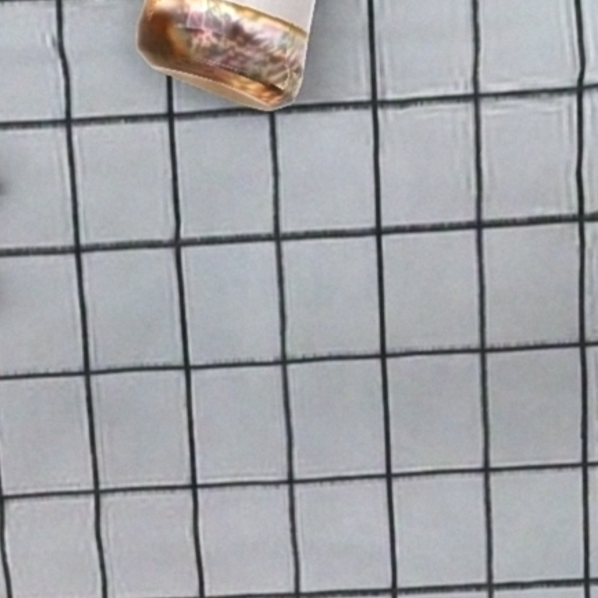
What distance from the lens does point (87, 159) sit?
1.303 feet

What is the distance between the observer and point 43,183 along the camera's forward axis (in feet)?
1.303

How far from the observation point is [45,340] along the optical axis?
405 millimetres

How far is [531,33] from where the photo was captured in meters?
0.401

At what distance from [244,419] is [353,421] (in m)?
0.042

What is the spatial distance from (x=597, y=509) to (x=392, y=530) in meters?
0.080

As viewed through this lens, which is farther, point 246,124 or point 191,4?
point 246,124

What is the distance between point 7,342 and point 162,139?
9.8 centimetres

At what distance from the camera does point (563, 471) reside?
16.75 inches

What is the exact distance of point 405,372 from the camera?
416 mm

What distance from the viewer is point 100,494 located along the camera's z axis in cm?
41.5

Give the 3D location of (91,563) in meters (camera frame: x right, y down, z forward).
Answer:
(-0.082, 0.104, 0.418)

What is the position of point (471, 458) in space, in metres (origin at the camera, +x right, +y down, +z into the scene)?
(0.067, 0.062, 0.422)

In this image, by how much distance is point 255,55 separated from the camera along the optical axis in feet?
1.104

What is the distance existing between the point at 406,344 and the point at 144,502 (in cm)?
11.9

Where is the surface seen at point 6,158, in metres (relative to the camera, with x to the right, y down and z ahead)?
(-0.110, -0.053, 0.396)

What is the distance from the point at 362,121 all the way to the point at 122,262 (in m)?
0.105

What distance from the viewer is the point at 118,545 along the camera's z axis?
0.417 m

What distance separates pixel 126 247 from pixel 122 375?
49 millimetres
